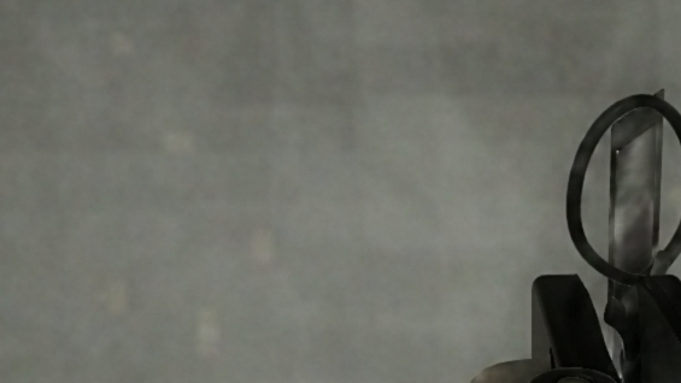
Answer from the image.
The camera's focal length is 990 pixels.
Query: If you stretched a string from the point at (556, 373) straight to the point at (605, 200), how long would it be, in millimeters?
Result: Approximately 96 mm.
Query: From the camera's point of view, is the point at (651, 216) or the point at (197, 300) farther away?
Result: The point at (197, 300).
Query: Depth estimate for the point at (556, 373), please. I need it in millimeters.
Result: Approximately 122 mm.
Query: From the camera's point of view, is the point at (467, 49) more than 100 mm away?
Result: Yes.
Query: Need depth of the point at (16, 205) from the camera. I need it in millimeters.
Result: Approximately 220 mm.
Query: How far does the point at (605, 200) lie from the point of view of this shot, in millimeters?
Result: Approximately 211 mm.
Query: How much distance lies between the point at (651, 216) and the point at (197, 300), point to point, in millimeters?
Result: Approximately 106 mm.
